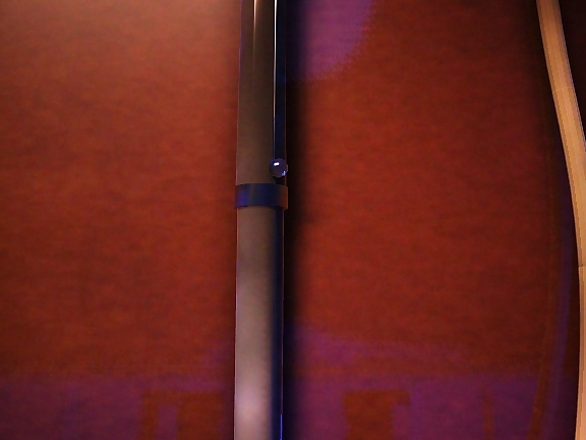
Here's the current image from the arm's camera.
What's the z-distance of the white cable at pixel (555, 39) from the camera? Roughly is fine.
Answer:
roughly 12 cm
What is the direct line distance between the white cable at pixel (555, 39) and the pen at pixel (264, 209)? Roughly is fine.
Answer:
roughly 7 cm
What is the depth value of the pen at pixel (264, 209)? Roughly is fine.
Answer:
roughly 11 cm
